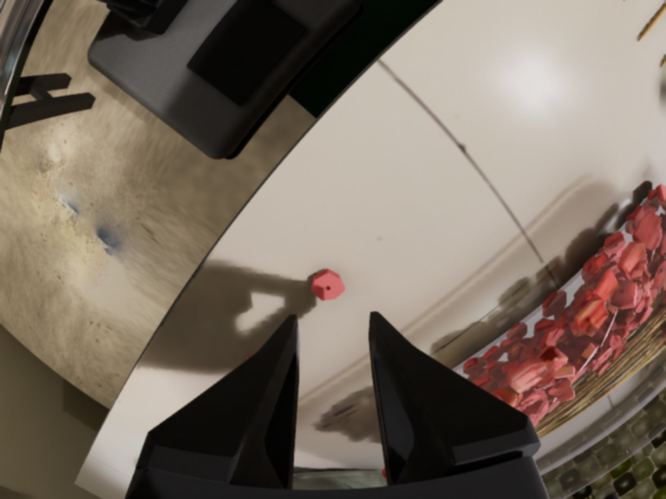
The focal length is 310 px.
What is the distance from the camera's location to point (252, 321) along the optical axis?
0.505 feet

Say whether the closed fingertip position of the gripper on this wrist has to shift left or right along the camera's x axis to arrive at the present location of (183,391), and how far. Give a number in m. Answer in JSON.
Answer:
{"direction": "left", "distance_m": 0.107}

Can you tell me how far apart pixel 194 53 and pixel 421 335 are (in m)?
0.63

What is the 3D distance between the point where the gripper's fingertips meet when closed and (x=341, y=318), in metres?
0.04

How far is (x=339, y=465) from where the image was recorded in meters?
0.25

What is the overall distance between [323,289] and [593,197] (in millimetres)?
152

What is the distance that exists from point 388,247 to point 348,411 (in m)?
0.13

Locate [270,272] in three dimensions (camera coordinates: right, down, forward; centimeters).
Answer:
(-2.8, 1.1, 14.0)

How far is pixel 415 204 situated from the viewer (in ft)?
0.41

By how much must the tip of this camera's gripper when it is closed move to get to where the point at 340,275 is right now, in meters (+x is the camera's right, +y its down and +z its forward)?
(0.003, -0.017, 0.024)

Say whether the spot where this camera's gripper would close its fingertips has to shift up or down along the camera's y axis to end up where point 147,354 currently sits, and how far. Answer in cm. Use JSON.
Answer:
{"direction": "down", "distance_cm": 3.9}

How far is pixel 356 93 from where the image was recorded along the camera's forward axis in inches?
4.08

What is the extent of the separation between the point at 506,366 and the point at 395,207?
0.11 m

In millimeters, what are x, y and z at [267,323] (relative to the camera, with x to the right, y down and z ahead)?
(-34, 38, 155)

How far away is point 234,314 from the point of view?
152 mm

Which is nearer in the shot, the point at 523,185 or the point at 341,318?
the point at 523,185

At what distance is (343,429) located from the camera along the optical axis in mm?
210

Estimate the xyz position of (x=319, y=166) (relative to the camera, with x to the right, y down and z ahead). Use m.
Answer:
(-0.005, -0.032, 0.117)

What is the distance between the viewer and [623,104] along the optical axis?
9.7 cm

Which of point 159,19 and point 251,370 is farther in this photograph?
point 159,19

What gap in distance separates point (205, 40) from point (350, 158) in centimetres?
56.9

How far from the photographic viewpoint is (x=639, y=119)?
0.10 meters

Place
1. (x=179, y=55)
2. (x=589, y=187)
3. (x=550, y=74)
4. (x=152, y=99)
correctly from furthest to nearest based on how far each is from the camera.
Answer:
(x=152, y=99), (x=179, y=55), (x=589, y=187), (x=550, y=74)

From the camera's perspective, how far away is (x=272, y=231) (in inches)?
5.11

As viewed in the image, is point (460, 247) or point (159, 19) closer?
point (460, 247)

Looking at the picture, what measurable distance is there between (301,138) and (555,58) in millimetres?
118

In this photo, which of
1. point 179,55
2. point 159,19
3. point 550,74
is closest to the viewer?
point 550,74
